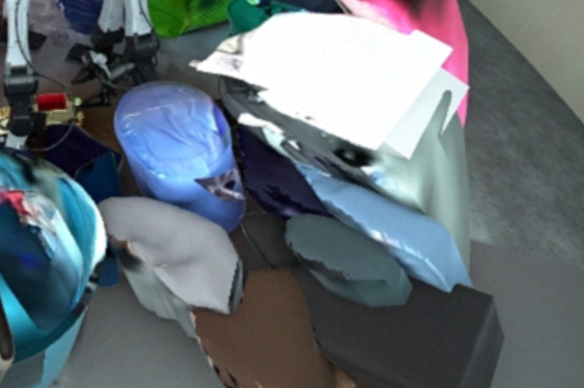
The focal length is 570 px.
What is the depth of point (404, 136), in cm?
132.2
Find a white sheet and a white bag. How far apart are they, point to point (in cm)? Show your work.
White sheet: pixel (328, 87), depth ~ 123.2 cm
White bag: pixel (169, 250), depth ~ 117.4 cm
Offset in the image plane ~ 49.5 cm
Depth offset = 123.2 - 117.4 = 5.8 cm
Total distance = sqrt(offset in the image plane**2 + depth offset**2) = sqrt(49.5**2 + 5.8**2) = 49.8 cm
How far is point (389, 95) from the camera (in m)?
1.294
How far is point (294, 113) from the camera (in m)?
1.156
